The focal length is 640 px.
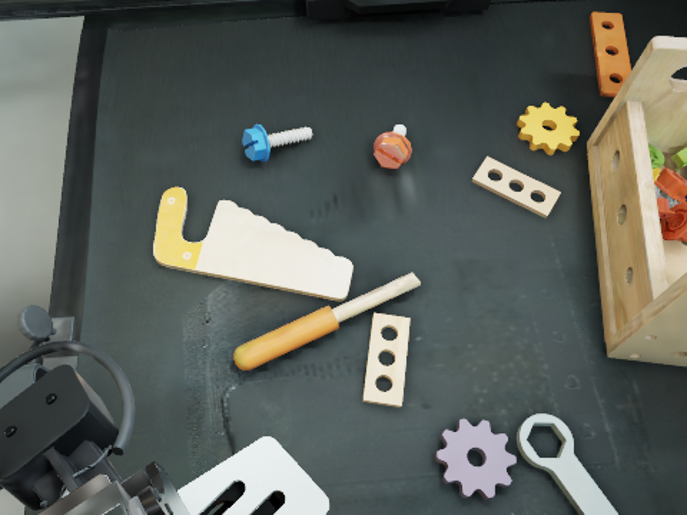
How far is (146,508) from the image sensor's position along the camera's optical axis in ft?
0.528

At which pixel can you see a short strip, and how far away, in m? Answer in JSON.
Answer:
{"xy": [487, 183], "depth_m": 0.568}

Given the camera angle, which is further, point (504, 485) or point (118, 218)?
point (118, 218)

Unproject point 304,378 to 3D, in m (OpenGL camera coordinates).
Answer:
(-0.030, -0.091, -0.484)

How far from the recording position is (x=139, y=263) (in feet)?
1.714

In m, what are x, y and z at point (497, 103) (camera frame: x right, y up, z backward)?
(0.145, 0.146, -0.620)

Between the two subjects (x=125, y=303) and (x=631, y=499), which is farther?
(x=125, y=303)

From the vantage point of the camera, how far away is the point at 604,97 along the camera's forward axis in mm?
628

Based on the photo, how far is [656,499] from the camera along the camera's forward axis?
45.7 centimetres

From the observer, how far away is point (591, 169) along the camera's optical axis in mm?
580

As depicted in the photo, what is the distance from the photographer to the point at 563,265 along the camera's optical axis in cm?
54.1

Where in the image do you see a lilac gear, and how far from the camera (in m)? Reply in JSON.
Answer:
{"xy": [483, 434], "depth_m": 0.462}

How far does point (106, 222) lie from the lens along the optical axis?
53.9 cm

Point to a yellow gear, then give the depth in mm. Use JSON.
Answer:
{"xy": [528, 125], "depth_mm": 597}

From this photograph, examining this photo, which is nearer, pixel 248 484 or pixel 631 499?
pixel 248 484

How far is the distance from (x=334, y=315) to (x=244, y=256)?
0.093 m

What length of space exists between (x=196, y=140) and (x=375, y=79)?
0.184 meters

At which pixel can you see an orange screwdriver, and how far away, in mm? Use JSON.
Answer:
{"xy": [319, 321], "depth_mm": 485}

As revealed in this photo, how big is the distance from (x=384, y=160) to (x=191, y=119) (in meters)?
0.187

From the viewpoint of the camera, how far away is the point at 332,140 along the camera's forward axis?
591 millimetres

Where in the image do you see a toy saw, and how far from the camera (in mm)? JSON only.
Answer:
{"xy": [235, 252], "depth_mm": 524}

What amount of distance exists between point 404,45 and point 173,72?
231 millimetres

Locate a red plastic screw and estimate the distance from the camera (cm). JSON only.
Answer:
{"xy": [398, 146], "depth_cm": 55.1}
